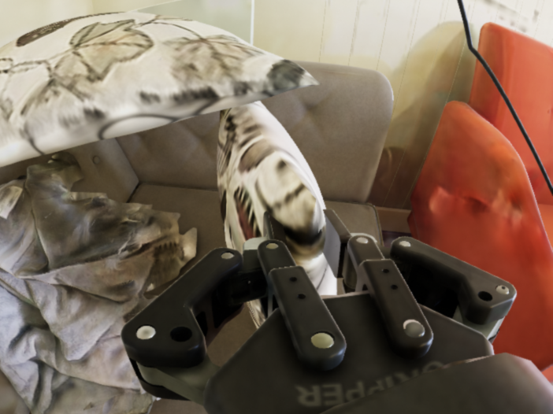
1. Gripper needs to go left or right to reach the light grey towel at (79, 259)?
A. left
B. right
A.
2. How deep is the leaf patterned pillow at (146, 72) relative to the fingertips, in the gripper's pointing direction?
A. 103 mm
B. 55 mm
A.
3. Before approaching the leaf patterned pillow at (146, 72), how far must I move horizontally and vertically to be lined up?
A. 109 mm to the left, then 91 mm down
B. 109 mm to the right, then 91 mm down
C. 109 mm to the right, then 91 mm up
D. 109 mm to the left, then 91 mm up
D.
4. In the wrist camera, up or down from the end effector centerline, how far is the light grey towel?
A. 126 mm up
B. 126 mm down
B.
